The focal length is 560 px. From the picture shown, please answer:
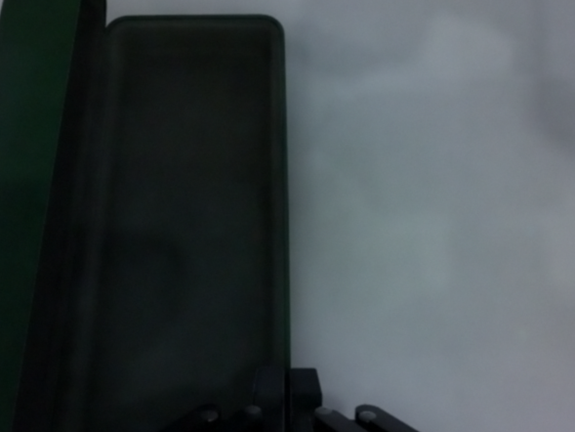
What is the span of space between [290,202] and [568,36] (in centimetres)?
14.6

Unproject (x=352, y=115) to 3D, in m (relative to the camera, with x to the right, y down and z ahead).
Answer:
(0.027, -0.041, 0.231)

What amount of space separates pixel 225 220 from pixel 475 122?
112 mm

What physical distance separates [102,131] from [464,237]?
13.5 cm

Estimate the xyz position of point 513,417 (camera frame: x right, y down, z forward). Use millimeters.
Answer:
(75, 66, 187)

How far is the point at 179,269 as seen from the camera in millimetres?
185

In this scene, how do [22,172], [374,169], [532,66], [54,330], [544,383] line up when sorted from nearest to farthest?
1. [22,172]
2. [54,330]
3. [544,383]
4. [374,169]
5. [532,66]

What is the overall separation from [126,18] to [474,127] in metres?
0.142

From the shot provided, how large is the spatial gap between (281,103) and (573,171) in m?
0.120

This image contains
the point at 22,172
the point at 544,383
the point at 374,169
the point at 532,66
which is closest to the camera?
the point at 22,172

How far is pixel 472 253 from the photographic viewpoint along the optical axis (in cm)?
20.9

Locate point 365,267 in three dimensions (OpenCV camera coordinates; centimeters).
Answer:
(2.8, 1.9, 20.6)

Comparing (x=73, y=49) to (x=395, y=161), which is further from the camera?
(x=395, y=161)

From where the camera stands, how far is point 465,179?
0.724ft

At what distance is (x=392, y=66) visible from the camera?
24.1 centimetres

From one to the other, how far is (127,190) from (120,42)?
5.7 cm

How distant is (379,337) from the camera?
0.644 feet

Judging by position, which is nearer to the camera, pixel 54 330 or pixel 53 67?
pixel 53 67

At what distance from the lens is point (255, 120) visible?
207 mm

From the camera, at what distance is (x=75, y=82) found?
7.49 inches

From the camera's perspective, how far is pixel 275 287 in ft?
0.556

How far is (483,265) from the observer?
0.207m

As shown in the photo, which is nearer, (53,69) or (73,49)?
(53,69)
